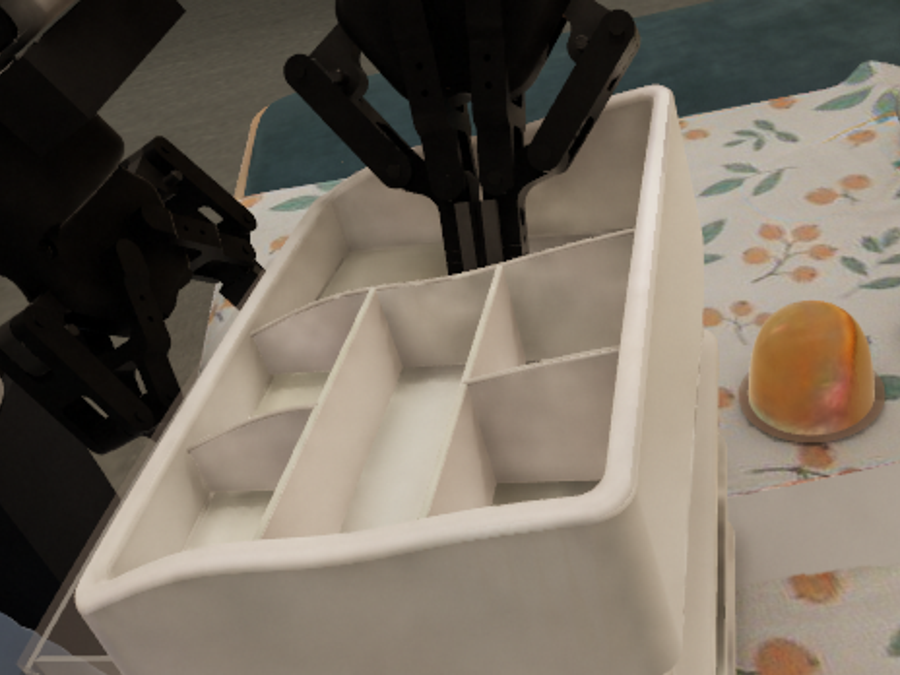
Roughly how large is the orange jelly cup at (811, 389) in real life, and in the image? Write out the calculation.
Actual size ≈ 7.9 cm
Edge pixels: (811, 301), (811, 441)
Size in the image = 441 − 301 = 140 px
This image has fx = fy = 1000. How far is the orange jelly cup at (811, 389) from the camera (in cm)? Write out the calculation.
Depth = focal length × actual size ÷ size in the image = 1000 × 7.9 ÷ 140 = 56.4 cm
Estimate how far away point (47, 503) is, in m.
0.741
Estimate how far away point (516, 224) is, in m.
0.351
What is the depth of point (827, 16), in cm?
103.6
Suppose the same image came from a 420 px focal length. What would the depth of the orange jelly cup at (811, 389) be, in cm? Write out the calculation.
Depth = focal length × actual size ÷ size in the image = 420 × 7.9 ÷ 140 = 23.7 cm
